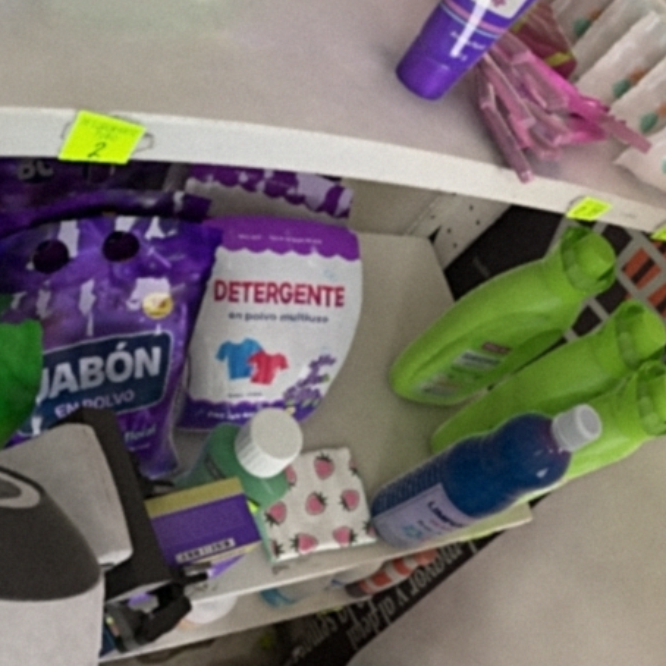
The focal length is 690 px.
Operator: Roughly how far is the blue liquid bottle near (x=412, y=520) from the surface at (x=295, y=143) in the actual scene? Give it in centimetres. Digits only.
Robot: 44.3
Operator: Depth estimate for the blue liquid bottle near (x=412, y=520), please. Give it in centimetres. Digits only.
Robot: 63.4
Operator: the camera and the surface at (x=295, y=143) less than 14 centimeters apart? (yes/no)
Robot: No.
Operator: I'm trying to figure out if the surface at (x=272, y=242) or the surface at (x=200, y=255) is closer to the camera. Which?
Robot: surface at (x=200, y=255)
